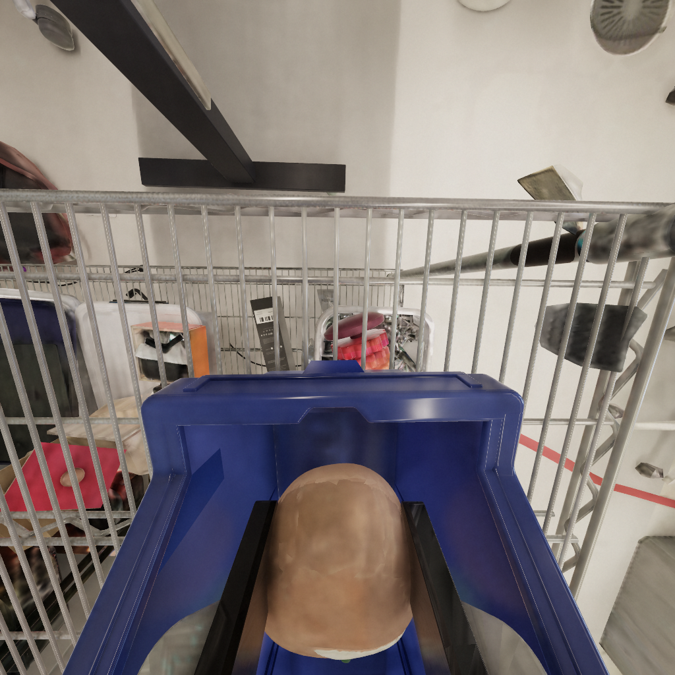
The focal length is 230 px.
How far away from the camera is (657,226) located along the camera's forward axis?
0.450ft

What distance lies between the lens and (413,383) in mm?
88

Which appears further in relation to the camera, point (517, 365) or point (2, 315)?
point (517, 365)

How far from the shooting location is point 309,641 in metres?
0.064

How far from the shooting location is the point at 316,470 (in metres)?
0.076

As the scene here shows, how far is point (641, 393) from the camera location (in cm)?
16.2

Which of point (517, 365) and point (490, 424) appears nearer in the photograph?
point (490, 424)

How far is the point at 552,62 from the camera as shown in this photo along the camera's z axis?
0.709 meters

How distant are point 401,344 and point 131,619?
1.936 feet

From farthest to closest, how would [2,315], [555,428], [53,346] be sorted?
1. [555,428]
2. [53,346]
3. [2,315]

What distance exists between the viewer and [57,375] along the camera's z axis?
1.768 ft

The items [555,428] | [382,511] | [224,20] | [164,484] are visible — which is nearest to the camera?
[382,511]

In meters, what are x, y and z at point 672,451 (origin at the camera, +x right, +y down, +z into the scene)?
(1.497, 0.512, 1.029)

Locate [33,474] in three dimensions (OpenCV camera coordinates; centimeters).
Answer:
(-47.5, 21.5, 35.9)

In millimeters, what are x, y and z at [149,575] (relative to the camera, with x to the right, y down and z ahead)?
(-57, 72, 70)

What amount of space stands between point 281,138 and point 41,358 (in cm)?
87.8

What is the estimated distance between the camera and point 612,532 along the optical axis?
44.33 inches

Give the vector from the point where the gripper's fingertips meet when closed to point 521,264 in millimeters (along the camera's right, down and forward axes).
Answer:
(118, -111, 68)

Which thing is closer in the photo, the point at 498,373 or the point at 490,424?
the point at 490,424

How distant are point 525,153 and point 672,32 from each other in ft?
1.669

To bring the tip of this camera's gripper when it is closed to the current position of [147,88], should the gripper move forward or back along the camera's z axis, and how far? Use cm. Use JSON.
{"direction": "forward", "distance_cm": 28.9}

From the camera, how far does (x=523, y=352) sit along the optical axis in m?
0.914

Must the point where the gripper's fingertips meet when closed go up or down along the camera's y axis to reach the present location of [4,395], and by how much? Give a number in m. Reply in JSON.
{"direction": "down", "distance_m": 0.070}

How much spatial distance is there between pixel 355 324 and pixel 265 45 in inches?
35.52

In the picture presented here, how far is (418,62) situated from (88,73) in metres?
1.003

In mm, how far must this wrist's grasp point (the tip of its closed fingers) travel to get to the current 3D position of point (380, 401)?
43
